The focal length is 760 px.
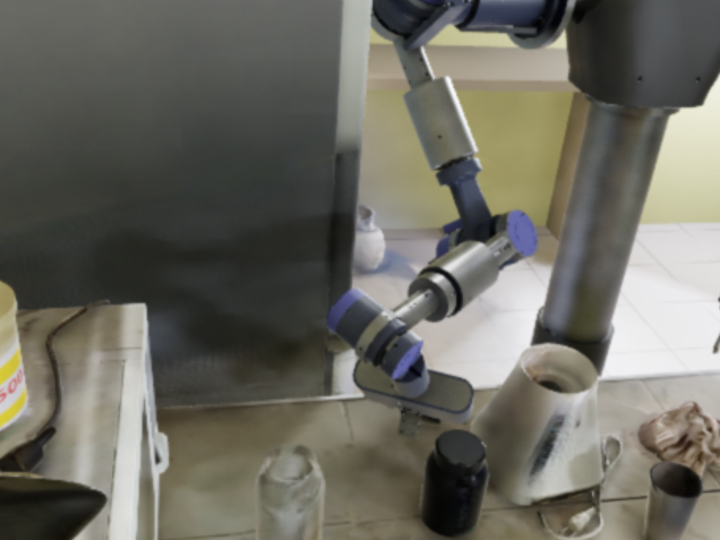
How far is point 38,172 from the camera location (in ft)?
3.337

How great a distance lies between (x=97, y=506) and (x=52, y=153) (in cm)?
57.3

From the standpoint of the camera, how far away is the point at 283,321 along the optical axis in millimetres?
1216

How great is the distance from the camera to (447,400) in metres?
0.982

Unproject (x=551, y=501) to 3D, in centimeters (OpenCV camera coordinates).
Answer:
(26.2, 31.6, 103.5)

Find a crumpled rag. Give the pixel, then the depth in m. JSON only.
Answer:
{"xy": [673, 431], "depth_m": 1.151}

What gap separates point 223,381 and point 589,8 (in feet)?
2.766

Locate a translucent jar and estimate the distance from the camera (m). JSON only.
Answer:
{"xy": [299, 502], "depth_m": 0.883}

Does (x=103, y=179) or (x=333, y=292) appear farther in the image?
(x=333, y=292)

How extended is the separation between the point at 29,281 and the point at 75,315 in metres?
0.265

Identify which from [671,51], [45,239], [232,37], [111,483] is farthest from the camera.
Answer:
[671,51]

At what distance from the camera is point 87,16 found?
0.931 metres

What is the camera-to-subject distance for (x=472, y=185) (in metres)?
1.161

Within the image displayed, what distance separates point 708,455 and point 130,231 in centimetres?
91.6

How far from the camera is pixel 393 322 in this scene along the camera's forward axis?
85.9cm

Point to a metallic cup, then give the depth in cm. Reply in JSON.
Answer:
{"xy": [678, 482], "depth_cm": 99.3}

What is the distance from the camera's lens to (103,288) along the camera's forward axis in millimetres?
1123

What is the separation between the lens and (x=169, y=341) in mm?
1194

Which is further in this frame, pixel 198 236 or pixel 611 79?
pixel 611 79

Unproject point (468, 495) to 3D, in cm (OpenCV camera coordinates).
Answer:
(13.5, 28.0, 94.3)
